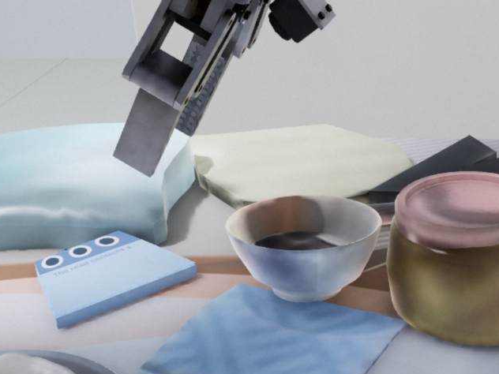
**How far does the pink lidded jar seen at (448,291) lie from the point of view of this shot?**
0.61 m

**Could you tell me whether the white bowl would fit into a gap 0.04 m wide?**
no

